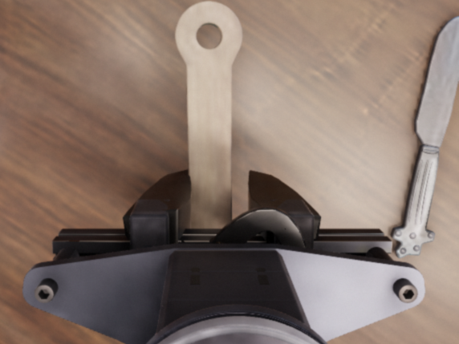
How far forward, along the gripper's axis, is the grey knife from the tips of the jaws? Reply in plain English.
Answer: Looks like 3.5 centimeters.
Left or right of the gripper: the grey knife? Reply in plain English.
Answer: I'm going with right.
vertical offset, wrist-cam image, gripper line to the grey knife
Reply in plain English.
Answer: Go 0.2 centimeters up.
